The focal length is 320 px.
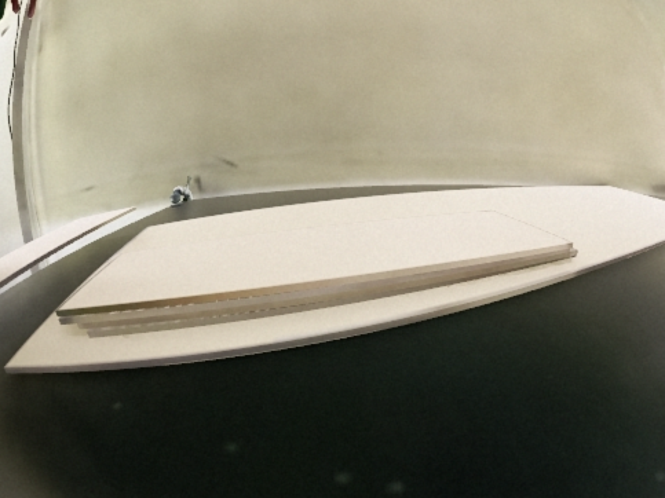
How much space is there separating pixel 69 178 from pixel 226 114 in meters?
0.28

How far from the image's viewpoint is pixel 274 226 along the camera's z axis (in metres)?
0.17

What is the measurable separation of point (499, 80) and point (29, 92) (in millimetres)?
683

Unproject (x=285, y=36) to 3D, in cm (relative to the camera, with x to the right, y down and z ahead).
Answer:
(-5.1, -22.6, 28.5)

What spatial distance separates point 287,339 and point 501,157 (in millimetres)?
333

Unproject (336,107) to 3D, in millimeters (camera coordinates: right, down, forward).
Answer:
(3, -146, 309)

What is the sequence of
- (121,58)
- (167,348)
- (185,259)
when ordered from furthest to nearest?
(121,58) > (185,259) > (167,348)

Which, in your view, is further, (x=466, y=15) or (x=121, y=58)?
(x=121, y=58)

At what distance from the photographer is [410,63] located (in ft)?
0.94

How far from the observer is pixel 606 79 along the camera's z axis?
254 millimetres

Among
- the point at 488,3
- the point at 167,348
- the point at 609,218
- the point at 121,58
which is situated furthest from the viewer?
the point at 121,58

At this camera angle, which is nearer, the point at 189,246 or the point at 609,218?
the point at 189,246

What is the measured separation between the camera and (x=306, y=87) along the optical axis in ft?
0.99

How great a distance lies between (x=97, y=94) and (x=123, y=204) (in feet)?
0.53

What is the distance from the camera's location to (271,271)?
0.274ft

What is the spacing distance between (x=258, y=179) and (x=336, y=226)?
0.796ft

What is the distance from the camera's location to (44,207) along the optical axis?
375 millimetres

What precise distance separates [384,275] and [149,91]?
0.39 meters

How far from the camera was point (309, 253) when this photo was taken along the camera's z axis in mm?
95

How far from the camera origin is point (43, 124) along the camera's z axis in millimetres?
329

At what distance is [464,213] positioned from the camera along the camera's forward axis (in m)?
0.13

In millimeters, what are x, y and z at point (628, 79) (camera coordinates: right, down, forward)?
(385, -230, 247)

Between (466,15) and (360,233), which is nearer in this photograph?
(360,233)
